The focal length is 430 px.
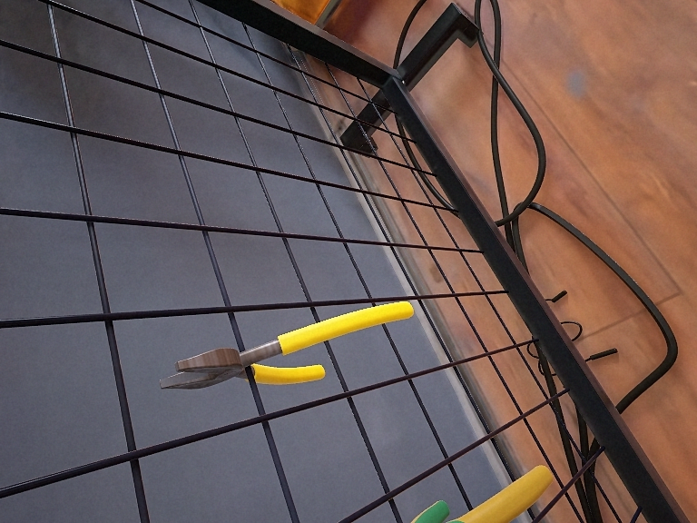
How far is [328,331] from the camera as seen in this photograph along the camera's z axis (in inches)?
10.45

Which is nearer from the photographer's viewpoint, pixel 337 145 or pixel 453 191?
pixel 337 145

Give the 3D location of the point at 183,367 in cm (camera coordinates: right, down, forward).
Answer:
(-8.5, 5.4, 22.2)

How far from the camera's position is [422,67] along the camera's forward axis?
0.723 metres

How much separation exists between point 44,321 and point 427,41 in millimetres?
688

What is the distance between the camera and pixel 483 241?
0.596 meters

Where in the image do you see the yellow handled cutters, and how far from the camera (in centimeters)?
(193, 369), 22.6 centimeters

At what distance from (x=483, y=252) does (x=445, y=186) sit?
0.117 meters

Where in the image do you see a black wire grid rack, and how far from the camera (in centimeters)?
(451, 179), 63.2 centimeters

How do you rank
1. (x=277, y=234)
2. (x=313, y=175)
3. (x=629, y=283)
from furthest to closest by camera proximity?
(x=629, y=283), (x=313, y=175), (x=277, y=234)

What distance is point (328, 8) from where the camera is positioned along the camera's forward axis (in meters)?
0.790

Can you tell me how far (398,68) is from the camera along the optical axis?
74.2 centimetres

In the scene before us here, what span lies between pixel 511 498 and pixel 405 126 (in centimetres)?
55.7

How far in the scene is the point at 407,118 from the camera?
69.1cm

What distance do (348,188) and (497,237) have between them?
244 mm

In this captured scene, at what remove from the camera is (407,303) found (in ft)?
0.990

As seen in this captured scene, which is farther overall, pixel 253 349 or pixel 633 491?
pixel 633 491

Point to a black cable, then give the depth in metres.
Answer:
(665, 329), 0.519 metres

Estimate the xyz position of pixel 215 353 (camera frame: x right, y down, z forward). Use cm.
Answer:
(-7.2, 5.0, 23.5)

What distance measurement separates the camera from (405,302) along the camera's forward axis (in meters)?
0.301
